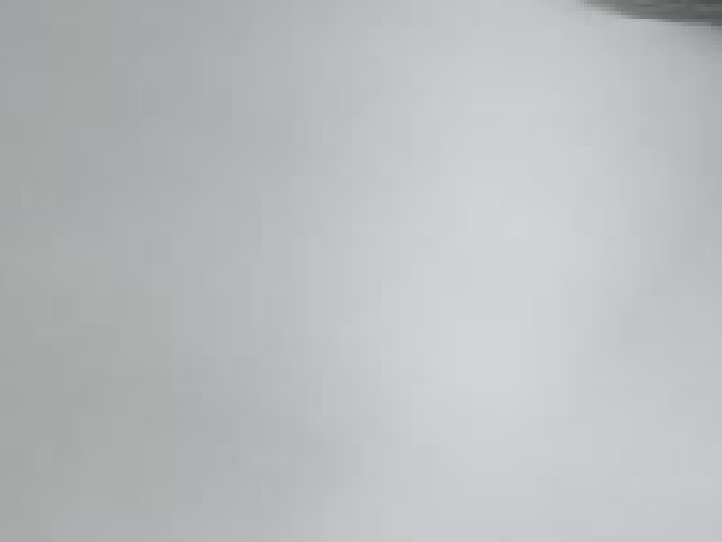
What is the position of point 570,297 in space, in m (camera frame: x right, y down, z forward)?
(0.018, 0.002, 0.271)

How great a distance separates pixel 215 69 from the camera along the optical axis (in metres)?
0.312

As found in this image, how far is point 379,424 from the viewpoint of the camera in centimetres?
24.7

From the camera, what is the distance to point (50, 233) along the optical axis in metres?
0.274

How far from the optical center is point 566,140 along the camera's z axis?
302 mm

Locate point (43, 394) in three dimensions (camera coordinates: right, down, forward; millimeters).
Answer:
(-25, 10, 247)

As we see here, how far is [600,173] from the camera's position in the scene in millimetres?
296

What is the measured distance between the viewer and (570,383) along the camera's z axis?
0.841 ft

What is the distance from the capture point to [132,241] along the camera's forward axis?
0.900 ft

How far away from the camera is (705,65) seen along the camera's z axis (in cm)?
32.3

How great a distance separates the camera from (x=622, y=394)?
255 millimetres
